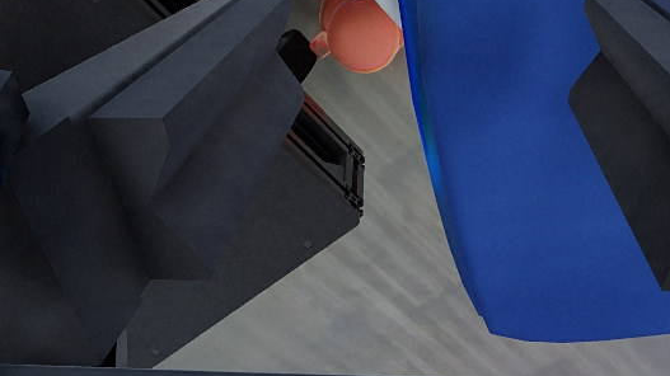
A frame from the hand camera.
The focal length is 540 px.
(1) Do we move right or left to line up with the spot at 655,302?
Solution: Going by the photo, right.
(2) Robot self-check: advance 0.059 metres in gripper direction; still short of the spot at 655,302? True or false?
Solution: False.
(3) Hey, is the spot at 474,26 within 0.01 metres of your fingertips right now? True or false?
Solution: False.
